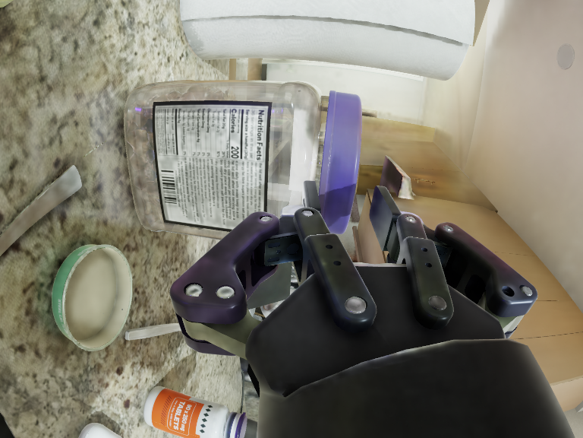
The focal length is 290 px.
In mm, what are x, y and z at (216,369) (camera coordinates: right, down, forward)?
(-141, 285, 484)

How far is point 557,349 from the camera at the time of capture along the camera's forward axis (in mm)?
681

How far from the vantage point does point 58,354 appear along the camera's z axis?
13.0 centimetres

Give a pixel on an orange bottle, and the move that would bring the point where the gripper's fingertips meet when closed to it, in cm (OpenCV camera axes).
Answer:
(209, 422), offset (-11.1, 21.1, 5.6)

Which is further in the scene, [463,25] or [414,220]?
[463,25]

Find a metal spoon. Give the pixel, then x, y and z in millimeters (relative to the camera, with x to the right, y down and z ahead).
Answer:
[20,223], at (-141, 2, 104)

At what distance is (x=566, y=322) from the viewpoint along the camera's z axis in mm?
788

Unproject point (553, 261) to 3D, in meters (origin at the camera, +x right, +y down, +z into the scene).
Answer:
(1.462, 0.236, 1.138)

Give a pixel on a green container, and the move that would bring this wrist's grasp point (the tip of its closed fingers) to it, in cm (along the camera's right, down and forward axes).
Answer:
(88, 312), offset (-17.4, 7.8, -0.9)

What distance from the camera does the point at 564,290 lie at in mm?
973

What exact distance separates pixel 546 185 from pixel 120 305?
1987mm

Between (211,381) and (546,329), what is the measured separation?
4.010 ft

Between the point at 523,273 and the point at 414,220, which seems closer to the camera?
the point at 414,220

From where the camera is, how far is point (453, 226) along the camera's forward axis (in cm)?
12.2

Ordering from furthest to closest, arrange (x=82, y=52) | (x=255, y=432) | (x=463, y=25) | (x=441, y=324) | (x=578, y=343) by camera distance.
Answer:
(x=578, y=343)
(x=255, y=432)
(x=463, y=25)
(x=82, y=52)
(x=441, y=324)

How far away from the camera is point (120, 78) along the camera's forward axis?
0.168m

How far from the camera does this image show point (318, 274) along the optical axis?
0.090 metres

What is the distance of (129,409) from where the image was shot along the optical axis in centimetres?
20.6

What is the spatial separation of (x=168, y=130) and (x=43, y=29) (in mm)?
109

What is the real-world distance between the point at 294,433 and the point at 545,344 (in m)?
1.249
